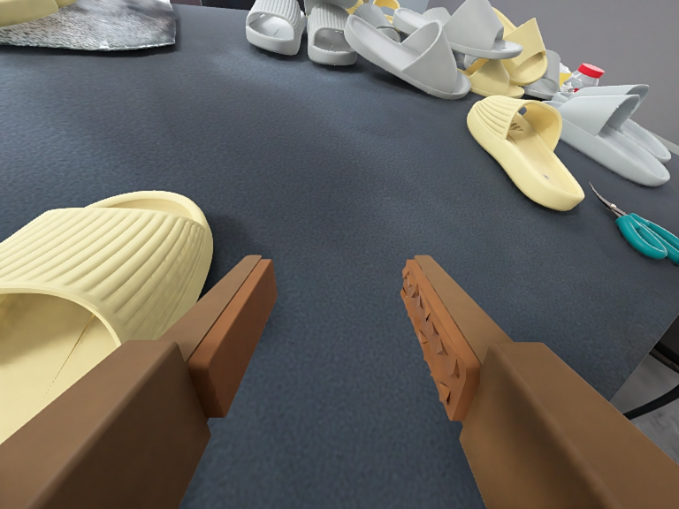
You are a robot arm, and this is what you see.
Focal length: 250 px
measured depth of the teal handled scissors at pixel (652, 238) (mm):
312
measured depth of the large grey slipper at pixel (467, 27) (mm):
472
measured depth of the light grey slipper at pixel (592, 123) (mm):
432
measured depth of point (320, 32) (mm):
549
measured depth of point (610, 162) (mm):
429
